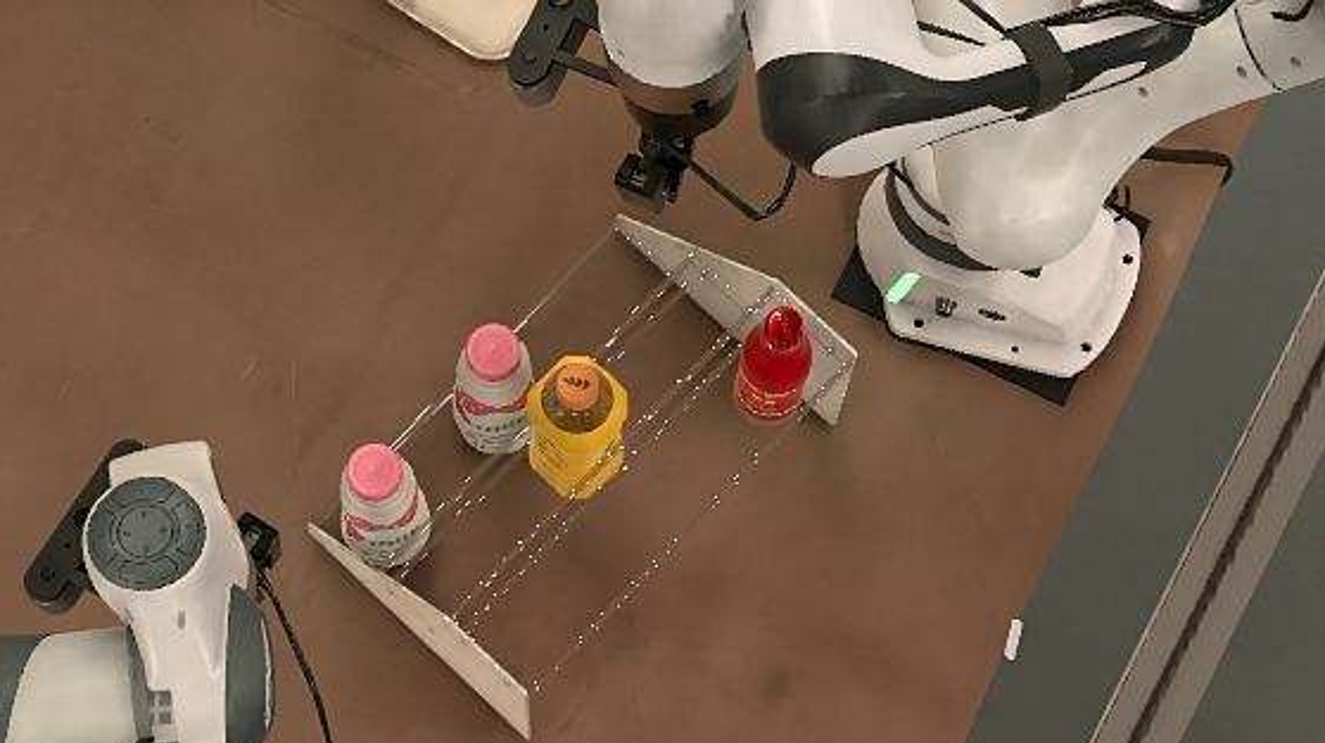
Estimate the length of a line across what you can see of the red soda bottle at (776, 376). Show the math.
Physical span: about 4.8 cm
Edges: (738, 368), (804, 383)
Apparent span = sqrt((804 - 738)^2 + (383 - 368)^2) = 68 px
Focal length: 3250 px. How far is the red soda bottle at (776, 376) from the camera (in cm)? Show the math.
Depth = focal length * physical span / apparent span = 3250 * 4.8 / 68 = 229.4 cm
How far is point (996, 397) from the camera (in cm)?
256.7
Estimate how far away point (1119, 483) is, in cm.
329.6
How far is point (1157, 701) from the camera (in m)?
1.29
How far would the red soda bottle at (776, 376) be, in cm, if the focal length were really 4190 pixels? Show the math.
Depth = focal length * physical span / apparent span = 4190 * 4.8 / 68 = 295.8 cm
